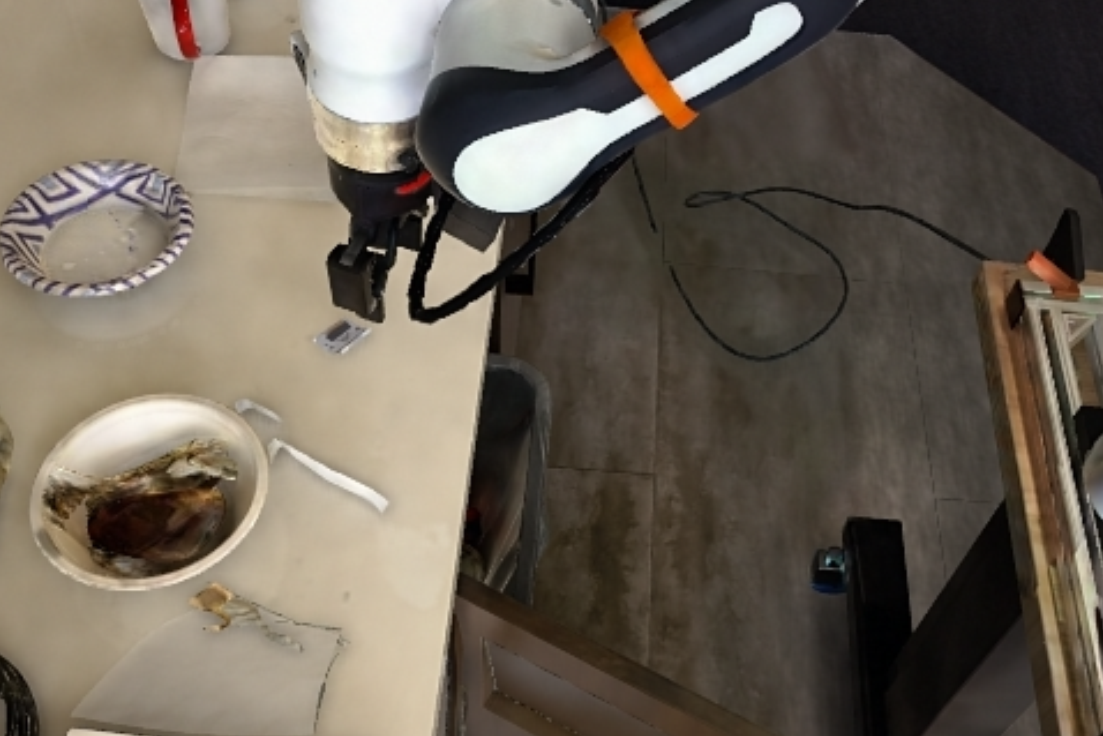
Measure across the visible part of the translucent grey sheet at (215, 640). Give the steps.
Actual span ≈ 10.0 cm
Opposite edges: (203, 733), (223, 588)
Apparent span = √((223 − 203)² + (733 − 588)²) = 146 px
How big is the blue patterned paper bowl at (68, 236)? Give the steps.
Actual span ≈ 15.2 cm
Opposite edges: (0, 227), (193, 227)
Apparent span = 193 − 0 = 193 px
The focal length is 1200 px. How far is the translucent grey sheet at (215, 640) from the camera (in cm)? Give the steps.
Distance from the camera = focal length × actual span ÷ apparent span = 1200 × 10.0 ÷ 146 = 82.2 cm
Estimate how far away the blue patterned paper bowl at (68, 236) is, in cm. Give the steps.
Distance from the camera = focal length × actual span ÷ apparent span = 1200 × 15.2 ÷ 193 = 94.5 cm
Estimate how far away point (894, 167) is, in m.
2.466
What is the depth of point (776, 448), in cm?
200.7
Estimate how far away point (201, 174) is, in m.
1.084
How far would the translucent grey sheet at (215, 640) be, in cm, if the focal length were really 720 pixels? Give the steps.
Distance from the camera = focal length × actual span ÷ apparent span = 720 × 10.0 ÷ 146 = 49.3 cm
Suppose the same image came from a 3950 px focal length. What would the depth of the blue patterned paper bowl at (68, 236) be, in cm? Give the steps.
Distance from the camera = focal length × actual span ÷ apparent span = 3950 × 15.2 ÷ 193 = 311.1 cm
